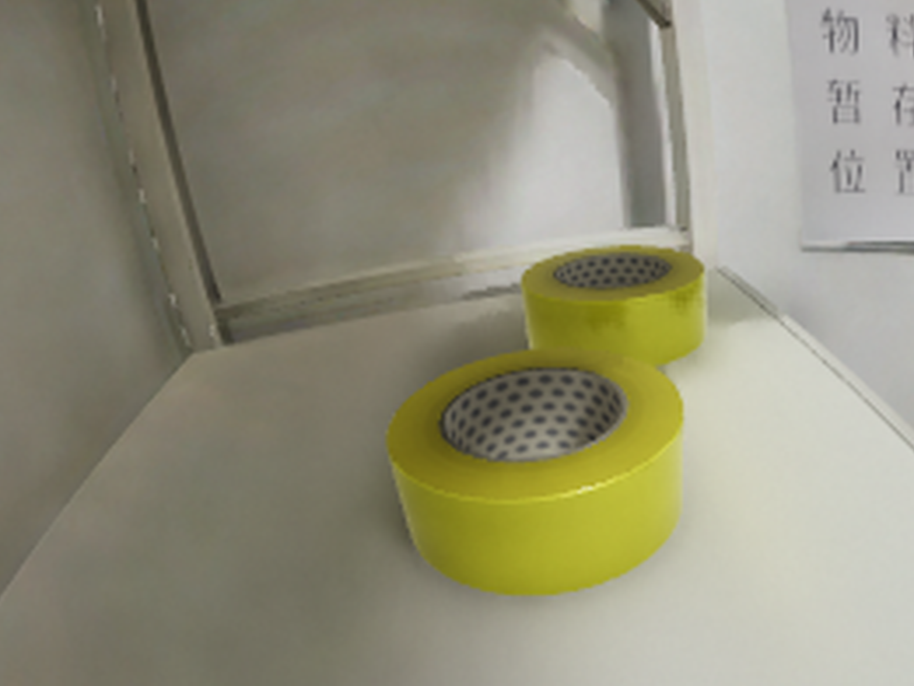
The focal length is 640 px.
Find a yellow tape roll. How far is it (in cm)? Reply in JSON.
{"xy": [607, 397], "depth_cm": 28.8}
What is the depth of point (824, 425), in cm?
30.9
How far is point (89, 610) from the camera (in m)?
0.27
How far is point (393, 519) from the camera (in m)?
0.30
